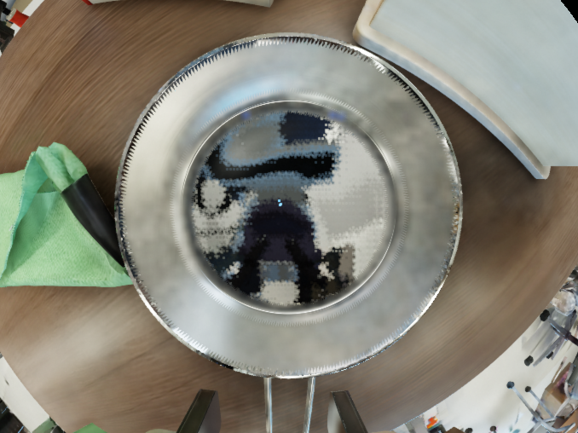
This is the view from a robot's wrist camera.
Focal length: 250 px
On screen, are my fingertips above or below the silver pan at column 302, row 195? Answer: The fingertips appear below the silver pan at column 302, row 195 in the picture.
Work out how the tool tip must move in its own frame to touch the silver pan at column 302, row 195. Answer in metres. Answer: Measured from the fingertips in the gripper's frame, the silver pan at column 302, row 195 lies 0.012 metres to the right, 0.090 metres up and 0.010 metres forward.
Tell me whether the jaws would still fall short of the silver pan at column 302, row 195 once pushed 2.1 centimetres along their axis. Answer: no
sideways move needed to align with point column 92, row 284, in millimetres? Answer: Approximately 94 millimetres to the left.
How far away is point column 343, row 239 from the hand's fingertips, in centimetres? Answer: approx 8.0 centimetres
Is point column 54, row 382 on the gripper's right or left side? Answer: The answer is left.
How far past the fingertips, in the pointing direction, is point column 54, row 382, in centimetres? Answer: Approx. 4.8 centimetres.
